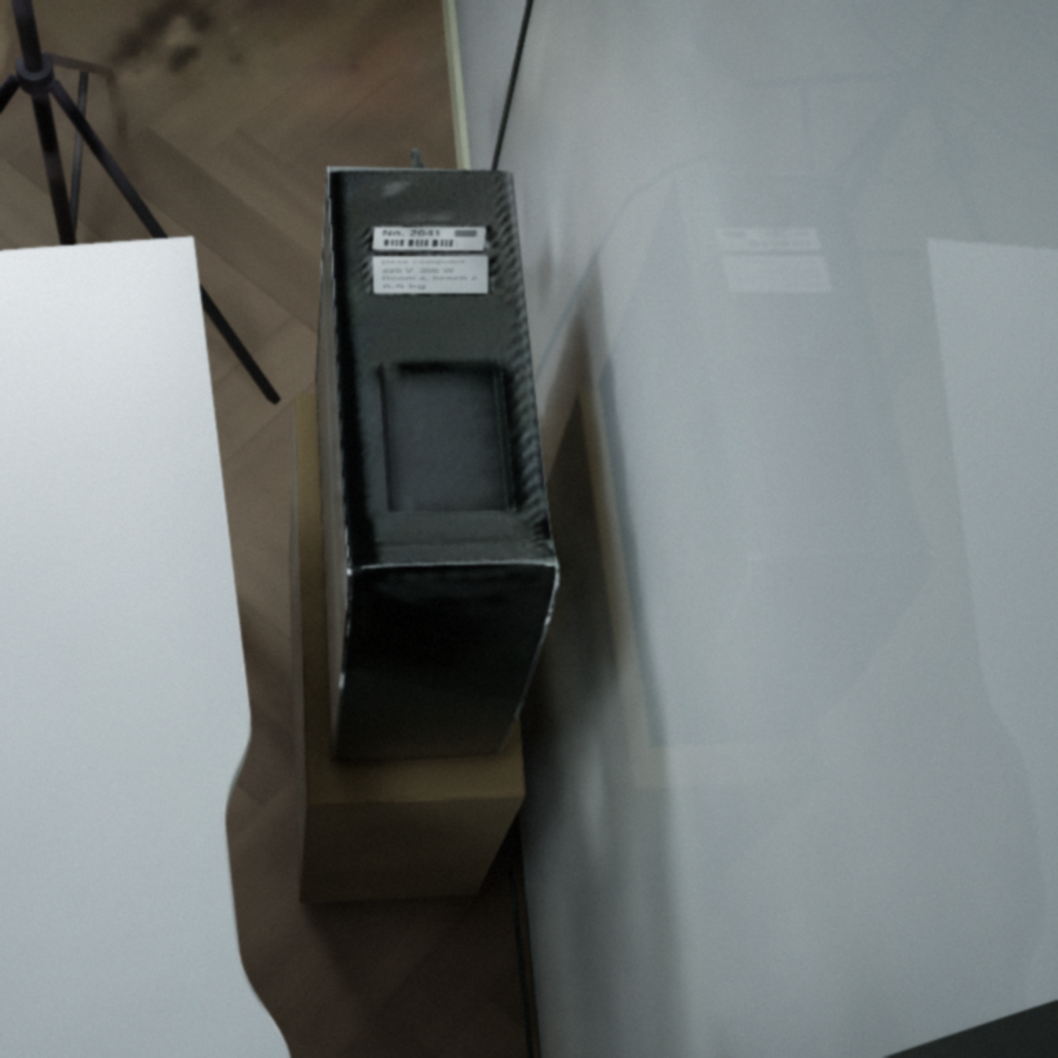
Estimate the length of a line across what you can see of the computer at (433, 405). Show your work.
Actual span ≈ 55.0 cm
Edge pixels: (424, 168), (448, 757)
Apparent span = √((448 − 424)² + (757 − 168)²) = 589 px
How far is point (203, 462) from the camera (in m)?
1.480
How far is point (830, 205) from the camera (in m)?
0.956
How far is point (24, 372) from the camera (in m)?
1.490
